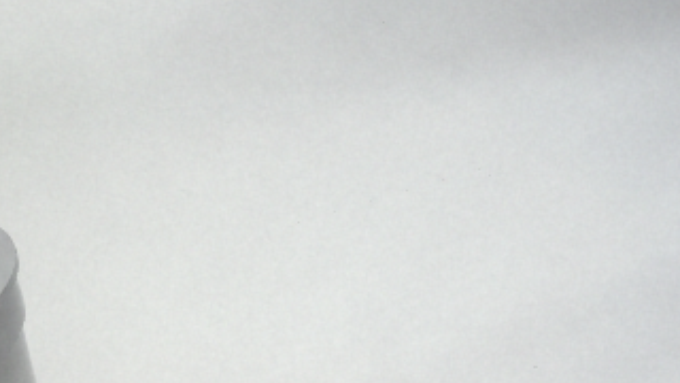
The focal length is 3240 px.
Q1. Give me the range from the camera to the spot at pixel [457, 90].
1) 22 centimetres 2) 48 centimetres 3) 102 centimetres 4) 219 centimetres
A1. 2

Q2. What depth does the camera see the spot at pixel [574, 26] at?
1) 152 centimetres 2) 49 centimetres 3) 104 centimetres 4) 71 centimetres
A2. 2

Q3. How far from the camera would you say the spot at pixel [655, 337] is?
1) 69 centimetres 2) 21 centimetres 3) 39 centimetres
A3. 3

Q4. Distance from camera: which is greater, the spot at pixel [207, 162] or the spot at pixel [542, 339]?
1) the spot at pixel [542, 339] 2) the spot at pixel [207, 162]
A4. 2

Q5. How far from the spot at pixel [457, 90] is the spot at pixel [107, 326]?
1) 22 centimetres 2) 13 centimetres 3) 7 centimetres
A5. 3

Q6. Estimate the distance that separates the spot at pixel [574, 26] and the spot at pixel [506, 194].
1) 4 centimetres 2) 6 centimetres
A6. 2

Q7. What is the depth value of the spot at pixel [107, 326]?
1) 20 centimetres 2) 44 centimetres 3) 10 centimetres
A7. 2

